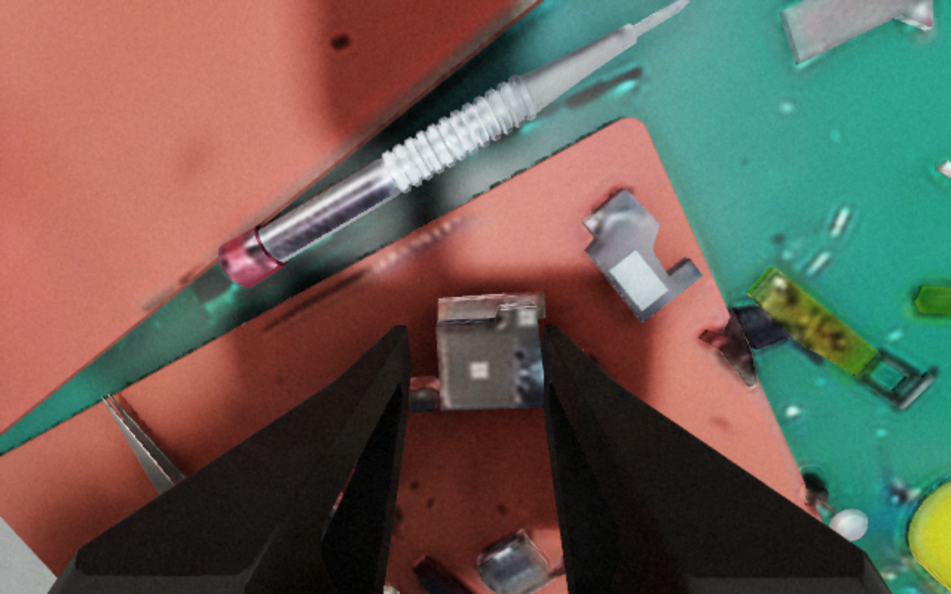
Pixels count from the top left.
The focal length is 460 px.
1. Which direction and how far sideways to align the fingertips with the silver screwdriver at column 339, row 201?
left by 0.033 m
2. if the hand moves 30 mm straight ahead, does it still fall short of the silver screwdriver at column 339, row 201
no
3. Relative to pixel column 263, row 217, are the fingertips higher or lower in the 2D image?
lower
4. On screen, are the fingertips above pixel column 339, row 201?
no
